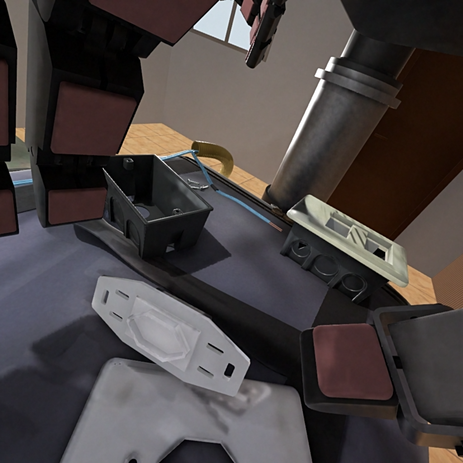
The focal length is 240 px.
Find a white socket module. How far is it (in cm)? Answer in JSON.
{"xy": [179, 337], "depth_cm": 12.1}
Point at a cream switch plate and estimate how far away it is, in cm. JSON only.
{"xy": [321, 217], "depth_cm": 23.8}
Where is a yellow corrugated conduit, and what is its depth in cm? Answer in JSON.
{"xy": [206, 147], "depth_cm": 38.4}
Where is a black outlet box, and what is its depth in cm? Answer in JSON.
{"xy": [164, 194], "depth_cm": 24.0}
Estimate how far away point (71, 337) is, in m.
0.14
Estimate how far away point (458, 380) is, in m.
0.06
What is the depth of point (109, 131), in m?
0.09
